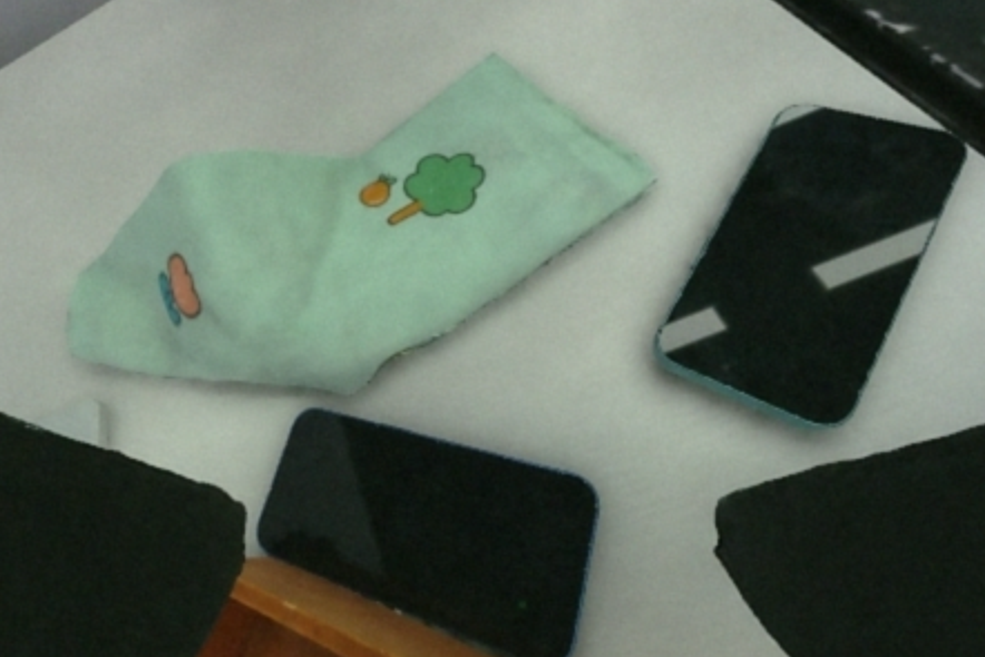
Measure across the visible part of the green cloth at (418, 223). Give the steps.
Real size ≈ 35.4 cm
Opposite edges: (69, 343), (632, 151)
Size in pixels = √((632 − 69)² + (343 − 151)²) = 595 px
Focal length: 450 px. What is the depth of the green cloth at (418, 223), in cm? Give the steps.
Distance from the camera = focal length × real size / size in pixels = 450 × 35.4 / 595 = 26.8 cm
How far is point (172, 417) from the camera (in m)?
0.266
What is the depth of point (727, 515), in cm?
7.9
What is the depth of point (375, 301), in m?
0.240
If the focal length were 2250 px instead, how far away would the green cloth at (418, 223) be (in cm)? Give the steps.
Distance from the camera = focal length × real size / size in pixels = 2250 × 35.4 / 595 = 133.9 cm
